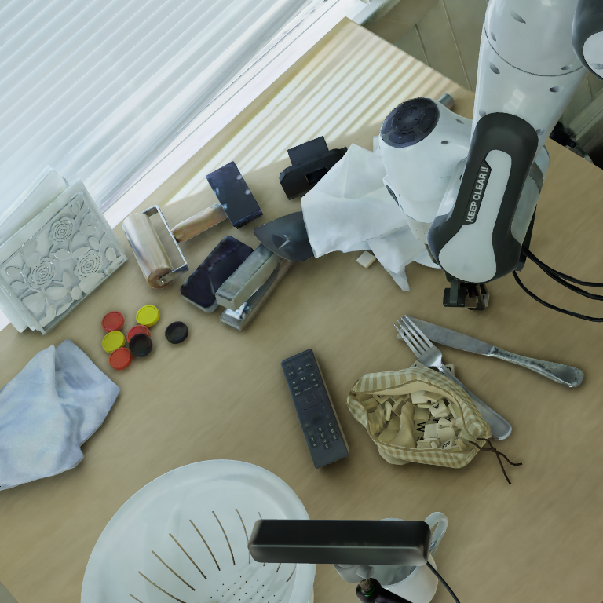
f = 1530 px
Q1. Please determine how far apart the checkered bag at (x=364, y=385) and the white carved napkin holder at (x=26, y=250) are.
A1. 49 centimetres

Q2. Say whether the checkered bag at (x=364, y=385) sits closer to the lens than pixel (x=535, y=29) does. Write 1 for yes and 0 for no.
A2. 0

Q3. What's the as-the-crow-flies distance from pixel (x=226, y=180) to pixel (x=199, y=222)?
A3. 7 centimetres

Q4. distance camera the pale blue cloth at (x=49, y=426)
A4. 196 centimetres

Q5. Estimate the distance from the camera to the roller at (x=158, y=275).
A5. 207 centimetres

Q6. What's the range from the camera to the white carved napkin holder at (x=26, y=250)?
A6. 200 centimetres

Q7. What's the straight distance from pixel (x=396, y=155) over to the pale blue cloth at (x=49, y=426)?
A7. 62 centimetres

